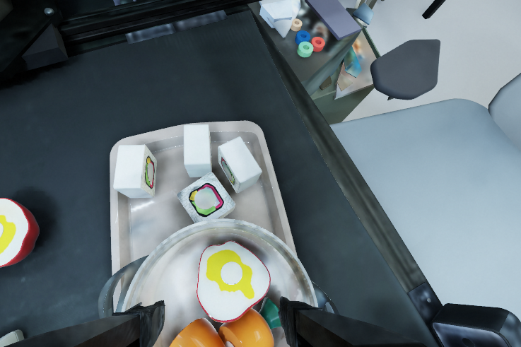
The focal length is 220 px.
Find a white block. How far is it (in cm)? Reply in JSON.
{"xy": [218, 205], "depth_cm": 18.6}
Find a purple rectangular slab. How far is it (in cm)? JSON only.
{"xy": [329, 13], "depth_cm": 60.1}
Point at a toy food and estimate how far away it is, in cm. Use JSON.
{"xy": [4, 239], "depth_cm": 16.6}
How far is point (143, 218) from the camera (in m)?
0.200
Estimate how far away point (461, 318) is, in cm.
16.7
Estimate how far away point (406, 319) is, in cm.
19.2
